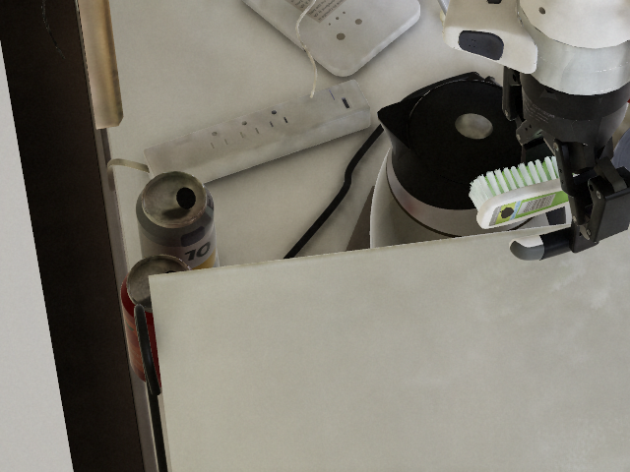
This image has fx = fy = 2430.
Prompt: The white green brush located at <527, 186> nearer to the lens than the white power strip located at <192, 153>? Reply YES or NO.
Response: YES

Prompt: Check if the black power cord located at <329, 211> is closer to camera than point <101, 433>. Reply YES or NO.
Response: YES

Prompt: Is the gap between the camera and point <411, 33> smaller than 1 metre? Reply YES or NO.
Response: NO

